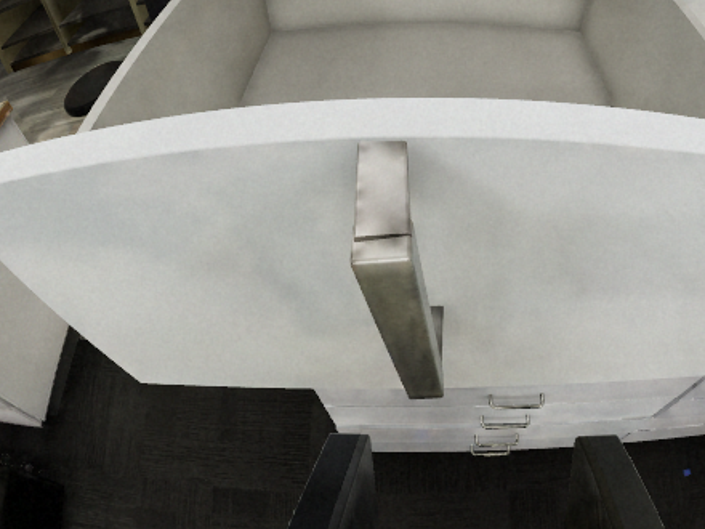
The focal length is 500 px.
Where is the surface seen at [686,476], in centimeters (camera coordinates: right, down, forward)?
(103.5, 66.9, 120.6)

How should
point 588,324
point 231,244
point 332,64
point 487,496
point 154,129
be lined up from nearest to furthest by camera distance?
point 154,129
point 231,244
point 588,324
point 332,64
point 487,496

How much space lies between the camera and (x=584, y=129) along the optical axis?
10.7cm

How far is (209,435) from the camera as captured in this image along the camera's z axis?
1531 mm

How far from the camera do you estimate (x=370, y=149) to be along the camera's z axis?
111mm

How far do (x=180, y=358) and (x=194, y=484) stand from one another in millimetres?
1441

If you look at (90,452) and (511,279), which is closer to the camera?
(511,279)

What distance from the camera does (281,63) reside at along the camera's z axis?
1.314ft

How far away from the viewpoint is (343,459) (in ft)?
0.231

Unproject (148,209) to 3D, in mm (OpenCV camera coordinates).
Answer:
(-60, -17, 138)

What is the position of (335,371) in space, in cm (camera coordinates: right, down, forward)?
(-0.8, 4.9, 22.9)

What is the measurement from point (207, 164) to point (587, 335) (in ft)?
0.516

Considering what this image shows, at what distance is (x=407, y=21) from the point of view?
41.7 centimetres

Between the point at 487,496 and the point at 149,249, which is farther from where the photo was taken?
the point at 487,496

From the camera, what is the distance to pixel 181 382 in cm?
25.9

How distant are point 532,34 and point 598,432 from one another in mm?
1043

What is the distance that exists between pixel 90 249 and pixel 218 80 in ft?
0.696

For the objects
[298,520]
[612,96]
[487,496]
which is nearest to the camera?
[298,520]

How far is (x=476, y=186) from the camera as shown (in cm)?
12.2

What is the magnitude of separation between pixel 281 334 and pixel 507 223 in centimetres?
10.6

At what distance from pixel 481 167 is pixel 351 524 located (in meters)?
0.086

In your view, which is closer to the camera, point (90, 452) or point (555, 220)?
point (555, 220)

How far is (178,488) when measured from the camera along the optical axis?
144.1cm
